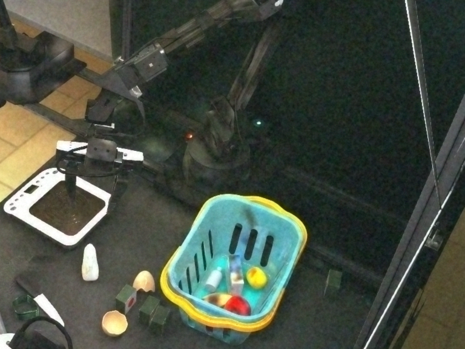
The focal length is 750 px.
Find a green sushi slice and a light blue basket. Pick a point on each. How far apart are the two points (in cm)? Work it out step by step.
Green sushi slice: at (333, 276), depth ~ 134.1 cm
Light blue basket: at (288, 251), depth ~ 131.9 cm
Gap in the image plane ~ 9.7 cm
Depth gap = 134.1 - 131.9 = 2.2 cm
Straight-line distance = sqrt(gap in the image plane**2 + depth gap**2) = sqrt(9.7**2 + 2.2**2) = 9.9 cm
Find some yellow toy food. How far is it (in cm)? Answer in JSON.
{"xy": [252, 276], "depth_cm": 133.8}
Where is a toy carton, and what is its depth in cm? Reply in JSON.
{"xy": [236, 271], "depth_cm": 131.7}
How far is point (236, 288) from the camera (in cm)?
130.9
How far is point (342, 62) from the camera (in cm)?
139.4
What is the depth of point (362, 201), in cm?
150.8
